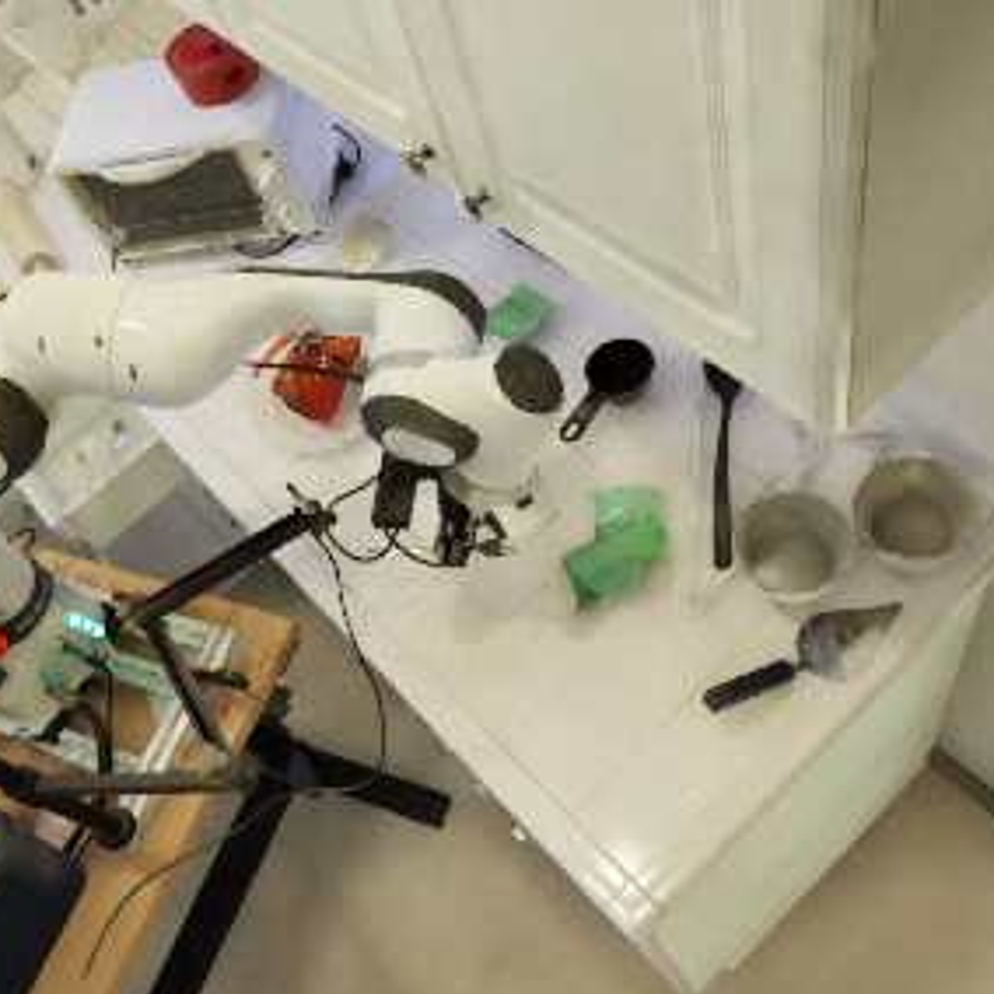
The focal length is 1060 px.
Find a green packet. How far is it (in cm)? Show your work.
Location: (621, 512)
Edges: (560, 553), (667, 545)
Apparent size = √((667 − 560)² + (553 − 545)²) = 107 px
Real size ≈ 12.7 cm
Depth = focal length × real size ÷ apparent size = 1060 × 12.7 ÷ 107 = 125.8 cm
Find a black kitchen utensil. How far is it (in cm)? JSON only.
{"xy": [610, 383], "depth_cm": 138.0}
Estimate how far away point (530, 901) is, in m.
2.000
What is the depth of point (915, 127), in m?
0.533
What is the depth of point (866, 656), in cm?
112.9
